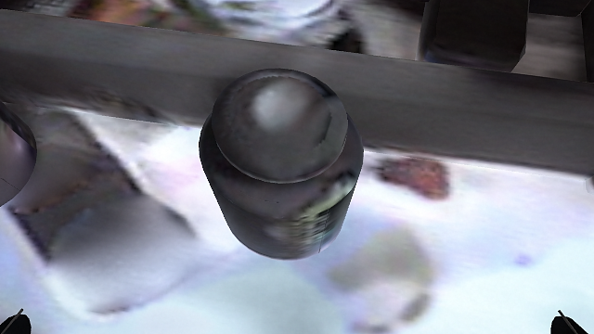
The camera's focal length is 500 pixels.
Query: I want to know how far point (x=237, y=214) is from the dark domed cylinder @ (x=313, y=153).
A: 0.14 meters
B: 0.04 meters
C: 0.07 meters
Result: B: 0.04 meters
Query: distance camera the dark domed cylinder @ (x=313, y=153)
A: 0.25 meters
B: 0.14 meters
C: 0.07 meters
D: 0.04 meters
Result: B: 0.14 meters
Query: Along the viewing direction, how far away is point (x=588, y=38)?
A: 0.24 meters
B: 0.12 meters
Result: A: 0.24 meters
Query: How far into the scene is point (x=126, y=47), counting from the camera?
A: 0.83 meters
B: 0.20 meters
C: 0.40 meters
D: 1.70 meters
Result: B: 0.20 meters
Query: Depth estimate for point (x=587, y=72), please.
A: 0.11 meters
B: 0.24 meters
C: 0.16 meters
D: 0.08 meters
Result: B: 0.24 meters
